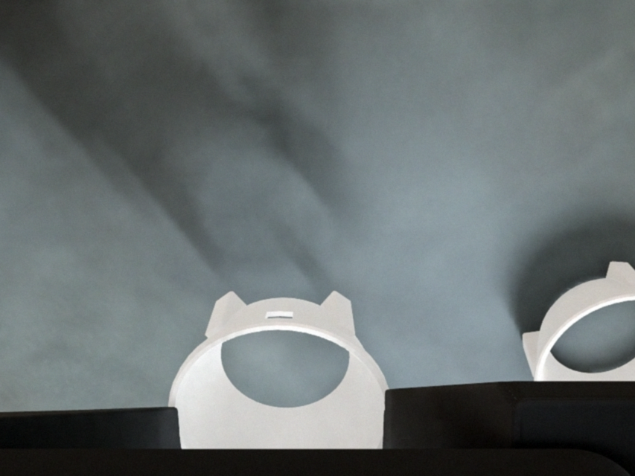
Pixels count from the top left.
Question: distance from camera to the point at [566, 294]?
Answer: 16 centimeters

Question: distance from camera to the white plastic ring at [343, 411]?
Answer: 14 centimeters

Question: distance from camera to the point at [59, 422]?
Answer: 8 centimeters

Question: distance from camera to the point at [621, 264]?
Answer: 16 centimeters

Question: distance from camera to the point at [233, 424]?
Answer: 14 centimeters

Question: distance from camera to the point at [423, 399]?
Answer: 9 centimeters

